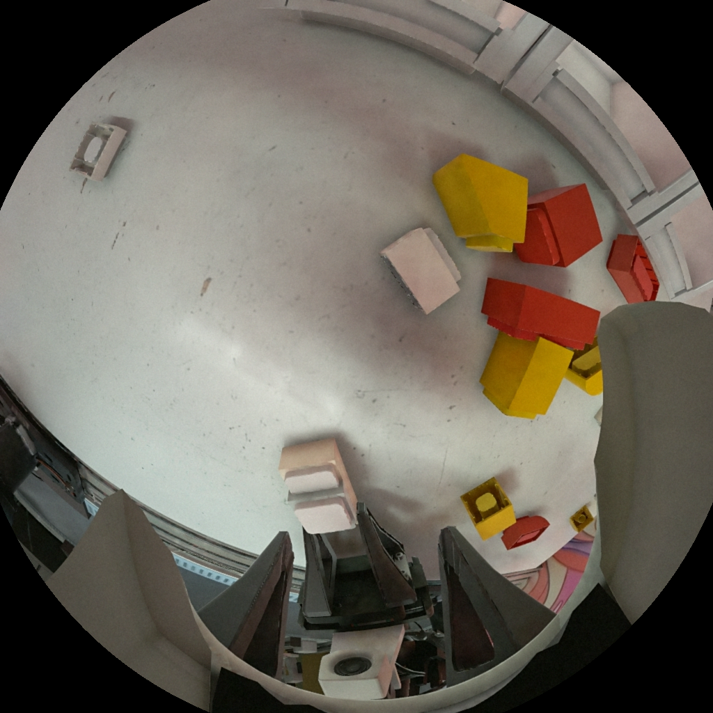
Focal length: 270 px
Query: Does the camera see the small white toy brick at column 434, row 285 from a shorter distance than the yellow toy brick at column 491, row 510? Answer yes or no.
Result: Yes.
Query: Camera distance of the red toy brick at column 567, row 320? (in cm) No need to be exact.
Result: 10 cm.
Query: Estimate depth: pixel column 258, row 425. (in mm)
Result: 139 mm.
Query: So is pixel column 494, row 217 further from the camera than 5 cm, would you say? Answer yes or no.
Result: Yes.
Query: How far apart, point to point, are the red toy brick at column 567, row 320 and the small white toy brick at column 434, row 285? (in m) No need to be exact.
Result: 0.07 m.
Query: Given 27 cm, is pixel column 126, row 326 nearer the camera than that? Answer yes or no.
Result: Yes.
